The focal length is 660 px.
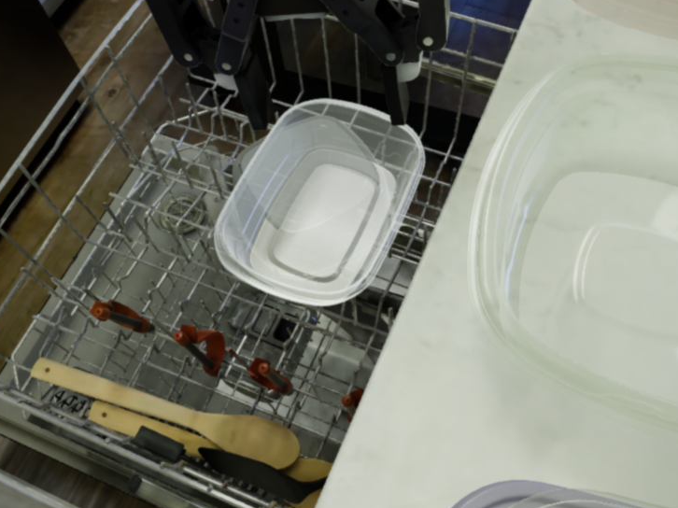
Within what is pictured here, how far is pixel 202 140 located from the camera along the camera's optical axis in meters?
1.504

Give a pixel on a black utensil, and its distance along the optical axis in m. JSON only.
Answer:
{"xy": [275, 482], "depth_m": 0.607}

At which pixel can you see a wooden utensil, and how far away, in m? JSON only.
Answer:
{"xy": [241, 435], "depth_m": 0.661}

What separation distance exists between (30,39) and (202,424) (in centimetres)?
96.5

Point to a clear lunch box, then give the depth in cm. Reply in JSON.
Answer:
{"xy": [337, 222], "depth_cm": 66.0}

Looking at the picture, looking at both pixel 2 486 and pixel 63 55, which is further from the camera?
pixel 63 55

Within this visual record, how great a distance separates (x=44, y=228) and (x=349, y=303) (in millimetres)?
924

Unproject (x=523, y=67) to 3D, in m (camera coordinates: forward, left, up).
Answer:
(0.380, -0.107, 0.108)

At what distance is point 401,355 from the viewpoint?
1.014 feet

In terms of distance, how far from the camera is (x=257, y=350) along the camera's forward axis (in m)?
1.095

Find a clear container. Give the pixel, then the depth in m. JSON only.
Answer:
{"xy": [574, 274], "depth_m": 0.321}

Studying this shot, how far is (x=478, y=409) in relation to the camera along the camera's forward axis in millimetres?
296

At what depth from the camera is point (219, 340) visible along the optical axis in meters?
0.699

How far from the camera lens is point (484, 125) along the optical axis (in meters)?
0.364

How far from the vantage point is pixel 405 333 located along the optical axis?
314 mm

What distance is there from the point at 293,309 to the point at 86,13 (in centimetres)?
106.7

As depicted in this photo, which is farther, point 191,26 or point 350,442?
point 191,26

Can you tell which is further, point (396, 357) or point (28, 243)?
point (28, 243)

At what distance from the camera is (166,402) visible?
683 millimetres

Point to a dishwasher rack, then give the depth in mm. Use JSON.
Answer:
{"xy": [146, 445], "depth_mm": 538}

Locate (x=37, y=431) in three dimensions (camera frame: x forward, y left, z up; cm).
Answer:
(102.8, 46.2, -27.4)

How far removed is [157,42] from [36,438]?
100.3cm
